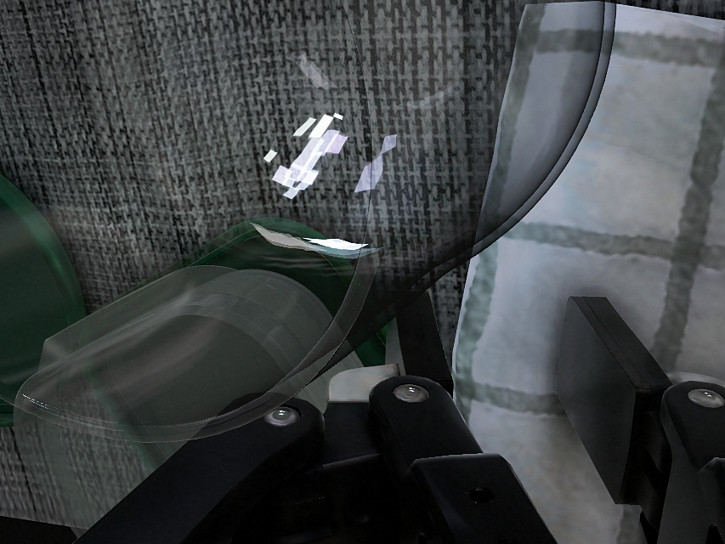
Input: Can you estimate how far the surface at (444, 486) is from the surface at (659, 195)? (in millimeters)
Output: About 88mm.
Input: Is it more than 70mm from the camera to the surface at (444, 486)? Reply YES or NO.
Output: YES
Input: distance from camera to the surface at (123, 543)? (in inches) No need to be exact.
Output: It's about 4in away.
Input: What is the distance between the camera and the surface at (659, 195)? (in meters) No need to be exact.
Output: Maybe 0.16m.
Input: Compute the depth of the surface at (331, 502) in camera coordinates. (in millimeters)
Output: About 122mm from the camera.
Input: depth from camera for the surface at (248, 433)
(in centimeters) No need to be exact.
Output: 11cm from the camera.
